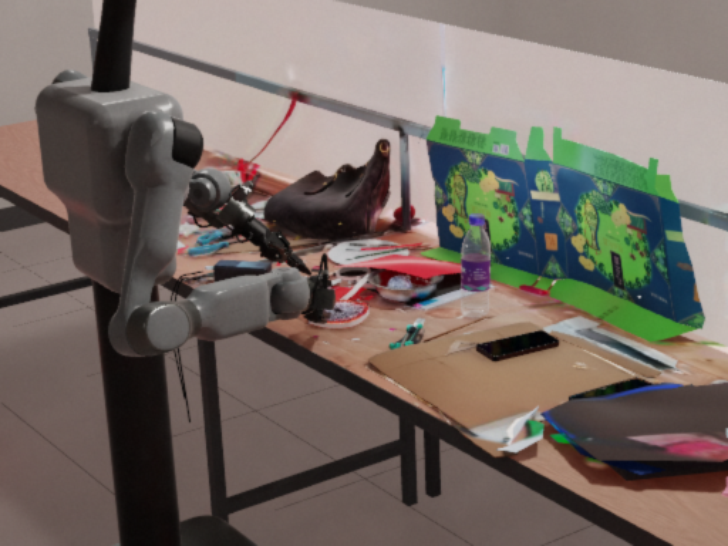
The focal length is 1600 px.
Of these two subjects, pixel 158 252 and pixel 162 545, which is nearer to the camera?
pixel 158 252

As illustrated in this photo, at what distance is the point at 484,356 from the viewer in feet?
10.616

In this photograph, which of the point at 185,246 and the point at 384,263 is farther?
the point at 185,246

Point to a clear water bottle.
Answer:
(478, 266)

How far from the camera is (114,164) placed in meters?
2.942

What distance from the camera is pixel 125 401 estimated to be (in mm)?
3209

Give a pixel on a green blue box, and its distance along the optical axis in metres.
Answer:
(620, 245), 3.371 metres

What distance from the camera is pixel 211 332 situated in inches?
115.40

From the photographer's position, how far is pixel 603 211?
3.387 metres

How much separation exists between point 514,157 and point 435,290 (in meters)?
0.350

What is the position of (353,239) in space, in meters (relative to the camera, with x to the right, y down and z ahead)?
(-0.027, -0.084, 3.993)

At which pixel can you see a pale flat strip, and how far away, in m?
(568, 329), 3.375 m

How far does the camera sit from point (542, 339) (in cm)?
328.1

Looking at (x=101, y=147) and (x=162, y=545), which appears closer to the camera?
(x=101, y=147)

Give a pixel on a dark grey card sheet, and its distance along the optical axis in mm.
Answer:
[661,414], 2886 mm

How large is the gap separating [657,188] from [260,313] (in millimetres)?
836

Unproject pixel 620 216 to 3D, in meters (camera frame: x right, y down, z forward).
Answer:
(0.536, -0.117, 3.332)

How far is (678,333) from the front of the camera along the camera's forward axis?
327.2 cm

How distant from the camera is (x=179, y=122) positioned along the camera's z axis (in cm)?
289.9

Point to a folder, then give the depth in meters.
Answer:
(639,391), 3.017 meters

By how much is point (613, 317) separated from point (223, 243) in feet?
3.509

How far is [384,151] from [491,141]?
48.0 cm
